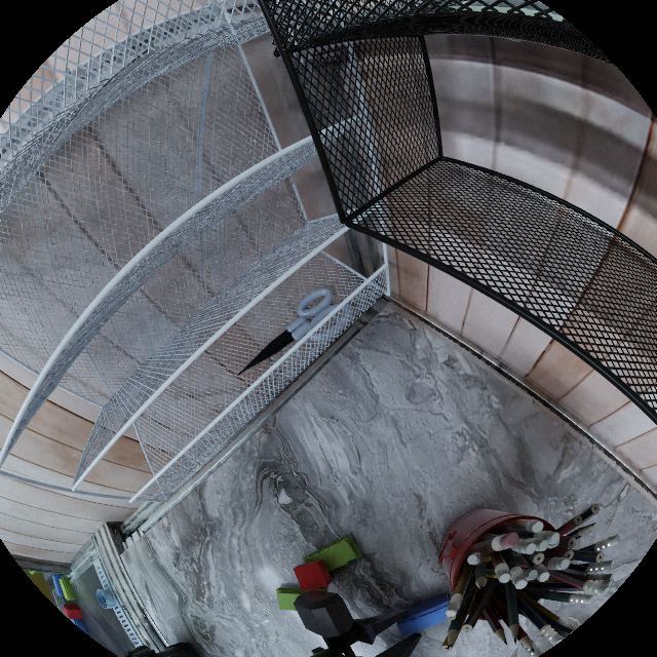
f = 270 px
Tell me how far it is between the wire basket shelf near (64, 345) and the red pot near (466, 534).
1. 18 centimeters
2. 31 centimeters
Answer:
2.
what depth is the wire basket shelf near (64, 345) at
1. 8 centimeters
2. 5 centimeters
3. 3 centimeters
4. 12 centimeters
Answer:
1.
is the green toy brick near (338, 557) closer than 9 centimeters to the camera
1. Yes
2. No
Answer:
2.
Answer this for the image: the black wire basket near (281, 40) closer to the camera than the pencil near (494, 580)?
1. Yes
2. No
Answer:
1.
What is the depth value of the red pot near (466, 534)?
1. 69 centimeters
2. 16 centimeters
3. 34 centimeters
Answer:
2.
